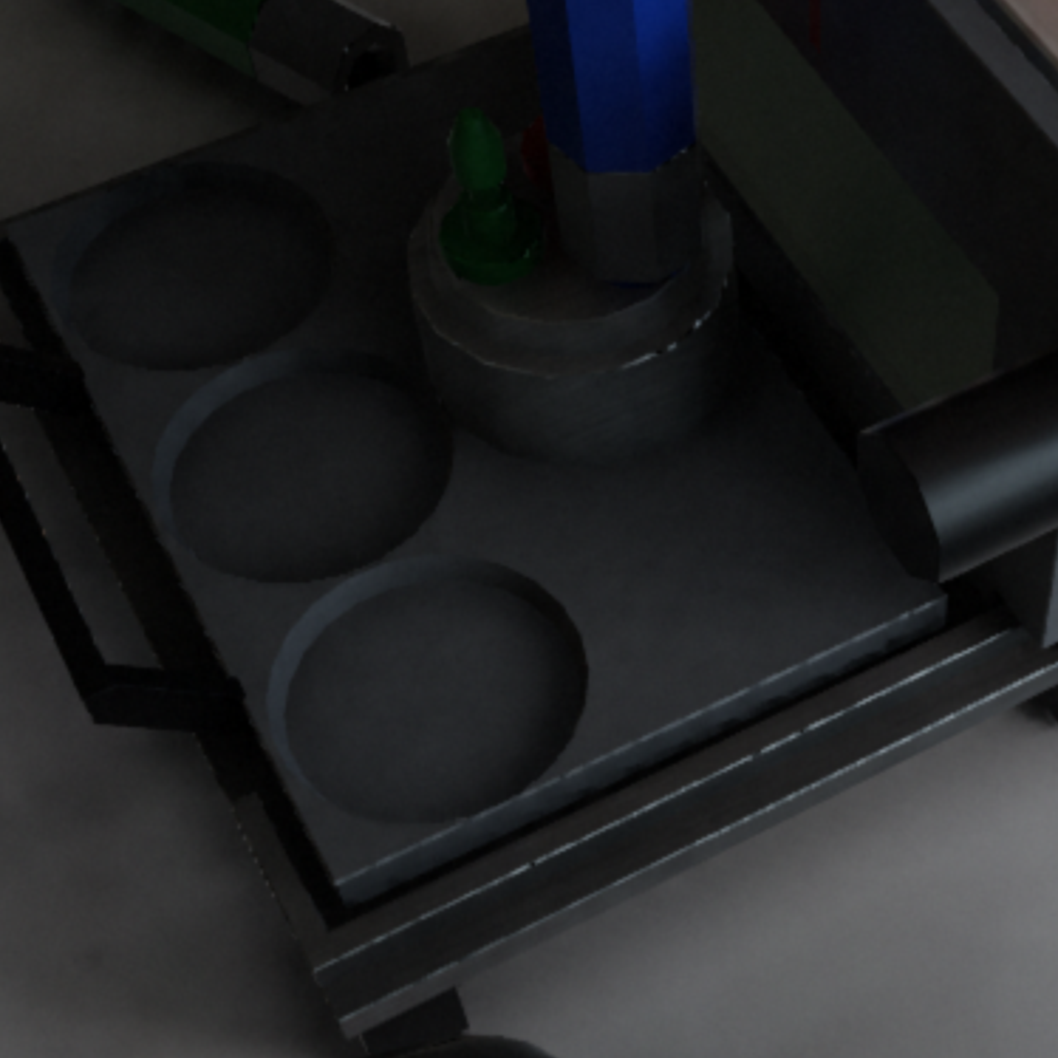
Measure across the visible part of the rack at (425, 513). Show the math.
Actual size ≈ 10.2 cm
Edges: (48, 628), (737, 301)
Size in pixels = √((737 − 48)² + (628 − 301)²) = 763 px
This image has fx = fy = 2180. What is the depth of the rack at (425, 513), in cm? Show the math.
Depth = focal length × actual size ÷ size in pixels = 2180 × 10.2 ÷ 763 = 29.1 cm
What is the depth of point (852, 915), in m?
0.314
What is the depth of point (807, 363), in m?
0.336
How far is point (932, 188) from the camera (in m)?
0.266
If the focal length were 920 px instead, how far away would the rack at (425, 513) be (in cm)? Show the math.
Depth = focal length × actual size ÷ size in pixels = 920 × 10.2 ÷ 763 = 12.3 cm
